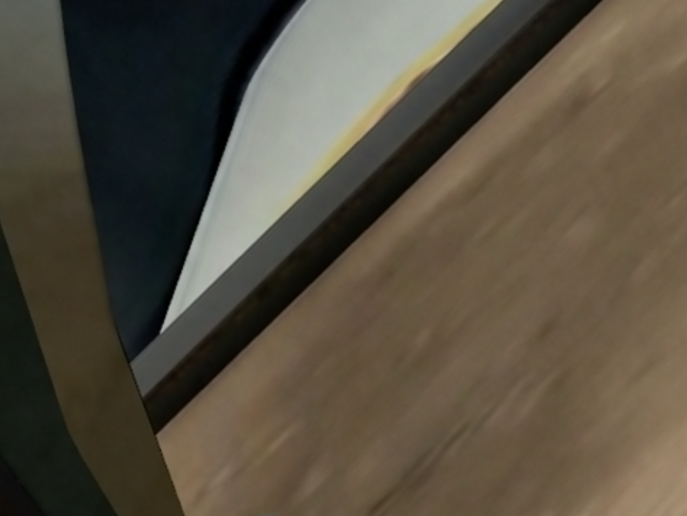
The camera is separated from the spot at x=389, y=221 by 753 mm.
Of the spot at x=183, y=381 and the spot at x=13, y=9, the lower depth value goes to the spot at x=13, y=9.
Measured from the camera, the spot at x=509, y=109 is 749 mm away.
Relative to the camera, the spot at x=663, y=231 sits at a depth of 641 mm.
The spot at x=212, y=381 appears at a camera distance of 762 mm.
